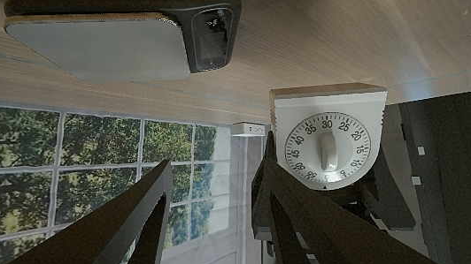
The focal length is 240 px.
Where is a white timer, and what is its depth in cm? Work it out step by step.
Position in the image: (323, 123)
Opposite edges: (274, 141), (381, 133)
Size in pixels = √((381 - 274)² + (141 - 133)²) = 107 px
Real size ≈ 7.8 cm
Depth = focal length · real size / size in pixels = 240 · 7.8 / 107 = 17.5 cm
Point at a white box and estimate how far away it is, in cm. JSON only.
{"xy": [250, 128], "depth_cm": 91.6}
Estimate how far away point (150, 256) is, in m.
0.089
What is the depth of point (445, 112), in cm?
143.5
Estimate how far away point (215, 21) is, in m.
0.217
